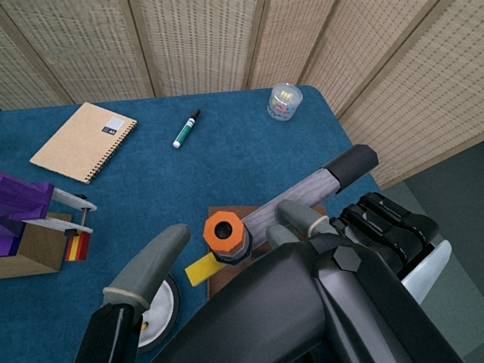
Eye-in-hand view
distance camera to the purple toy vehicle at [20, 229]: 31 cm
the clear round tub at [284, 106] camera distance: 60 cm
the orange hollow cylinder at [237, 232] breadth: 2 cm
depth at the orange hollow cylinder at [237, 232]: 11 cm
